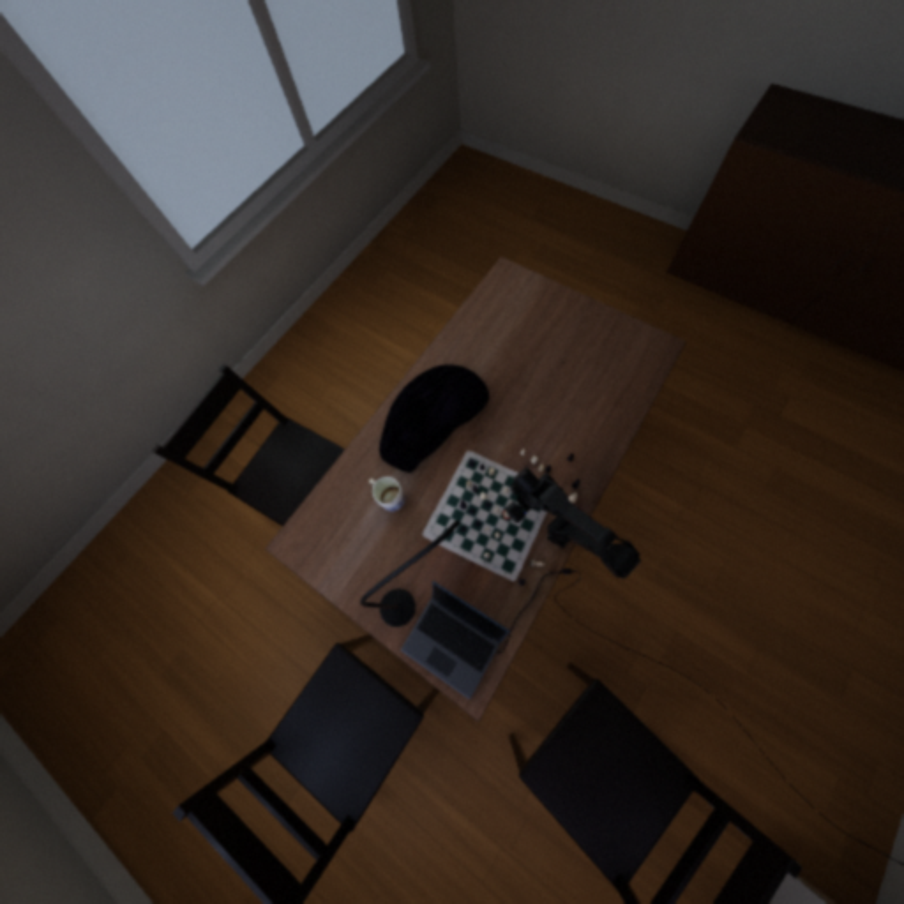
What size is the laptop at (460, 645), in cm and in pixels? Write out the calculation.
Real size ≈ 26.0 cm
Opposite edges: (418, 618), (488, 664)
Size in pixels = √((488 − 418)² + (664 − 618)²) = 84 px
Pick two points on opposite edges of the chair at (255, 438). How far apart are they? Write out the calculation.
Real size ≈ 41.6 cm
Opposite edges: (221, 487), (277, 408)
Size in pixels = √((277 − 221)² + (487 − 408)²) = 97 px
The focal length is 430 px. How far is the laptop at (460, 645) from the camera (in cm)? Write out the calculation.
Depth = focal length × real size ÷ size in pixels = 430 × 26.0 ÷ 84 = 133.1 cm
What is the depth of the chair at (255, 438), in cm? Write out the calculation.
Depth = focal length × real size ÷ size in pixels = 430 × 41.6 ÷ 97 = 184.4 cm
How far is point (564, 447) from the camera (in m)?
1.588
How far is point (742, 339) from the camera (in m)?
2.518
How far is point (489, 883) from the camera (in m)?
1.732
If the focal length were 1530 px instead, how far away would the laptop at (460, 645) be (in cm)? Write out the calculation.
Depth = focal length × real size ÷ size in pixels = 1530 × 26.0 ÷ 84 = 473.6 cm
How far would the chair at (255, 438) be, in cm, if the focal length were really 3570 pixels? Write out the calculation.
Depth = focal length × real size ÷ size in pixels = 3570 × 41.6 ÷ 97 = 1531.1 cm
